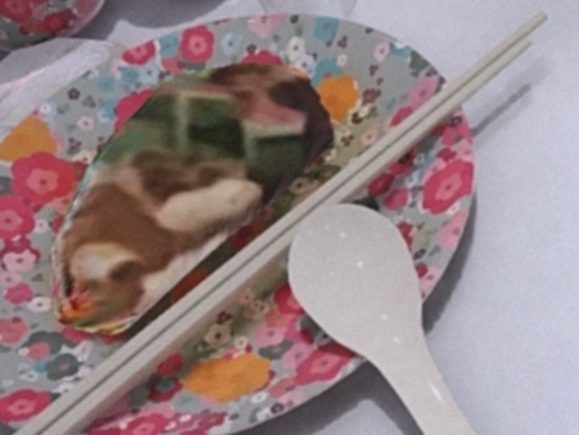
distance camera to the surface at <92, 75>: 21.2 in
point-to-point distance the white spoon at <367, 302>–the beige chopstick at <89, 408>: 3.9 in
the white spoon at <367, 302> or the surface at <433, 89> farther away: the surface at <433, 89>
